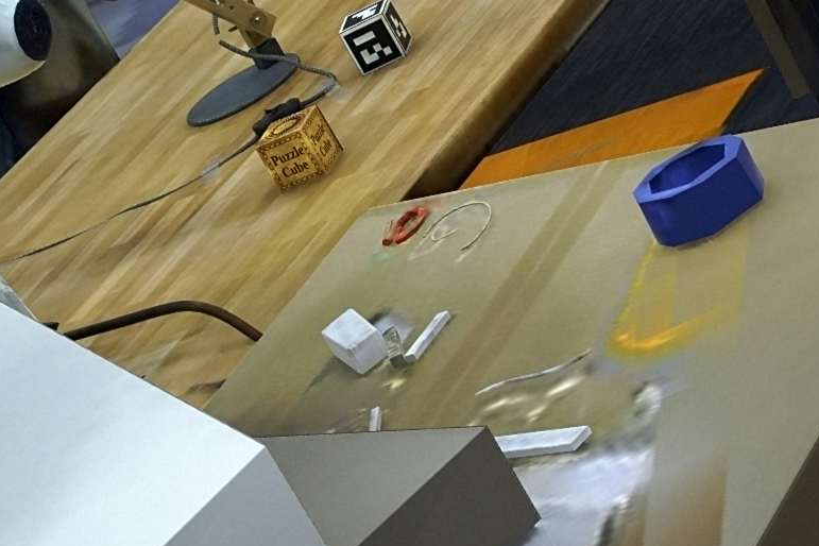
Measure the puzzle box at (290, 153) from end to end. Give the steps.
Actual span ≈ 8.4 cm
Edge pixels: (266, 168), (332, 129)
Span in the image = √((332 - 266)² + (168 - 129)²) = 77 px
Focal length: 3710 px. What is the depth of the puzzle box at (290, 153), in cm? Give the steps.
Distance = focal length × actual span / span in the image = 3710 × 8.4 / 77 = 404.7 cm
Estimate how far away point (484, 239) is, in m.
3.356
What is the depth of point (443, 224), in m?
3.450
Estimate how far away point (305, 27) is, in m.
4.437
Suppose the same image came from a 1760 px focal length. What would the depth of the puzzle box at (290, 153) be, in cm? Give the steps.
Distance = focal length × actual span / span in the image = 1760 × 8.4 / 77 = 192.0 cm
